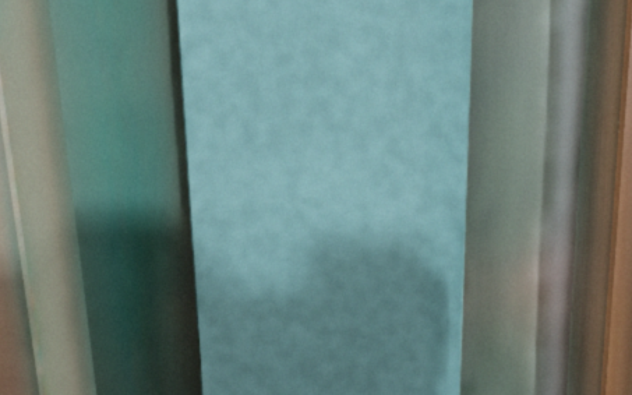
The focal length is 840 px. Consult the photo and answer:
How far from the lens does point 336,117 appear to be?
147mm

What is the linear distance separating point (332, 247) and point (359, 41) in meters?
0.038

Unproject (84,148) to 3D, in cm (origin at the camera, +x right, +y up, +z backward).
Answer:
(-4.6, 1.0, -17.0)

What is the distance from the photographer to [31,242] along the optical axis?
15.2 centimetres

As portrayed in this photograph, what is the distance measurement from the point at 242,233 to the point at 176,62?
0.119ft

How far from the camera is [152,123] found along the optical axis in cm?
16.7

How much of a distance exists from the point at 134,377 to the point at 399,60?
92 millimetres

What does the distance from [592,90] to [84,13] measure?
9.6 centimetres

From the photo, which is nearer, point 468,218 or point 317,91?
point 317,91

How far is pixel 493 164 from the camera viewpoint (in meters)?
0.166

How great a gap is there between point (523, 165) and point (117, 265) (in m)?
0.085

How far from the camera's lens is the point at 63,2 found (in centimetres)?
16.1

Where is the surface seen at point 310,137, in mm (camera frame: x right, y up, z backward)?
(-1, 11, -148)

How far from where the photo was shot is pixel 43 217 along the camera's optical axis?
158mm

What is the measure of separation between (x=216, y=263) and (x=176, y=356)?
0.117 ft

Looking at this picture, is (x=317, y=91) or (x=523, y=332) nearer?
(x=317, y=91)

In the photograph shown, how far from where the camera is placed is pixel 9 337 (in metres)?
0.154

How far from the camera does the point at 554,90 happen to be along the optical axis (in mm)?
160

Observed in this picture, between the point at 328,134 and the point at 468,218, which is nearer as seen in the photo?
the point at 328,134

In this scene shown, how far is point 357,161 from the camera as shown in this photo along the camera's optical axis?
149 millimetres

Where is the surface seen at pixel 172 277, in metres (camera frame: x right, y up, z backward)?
(-0.030, -0.016, -0.177)
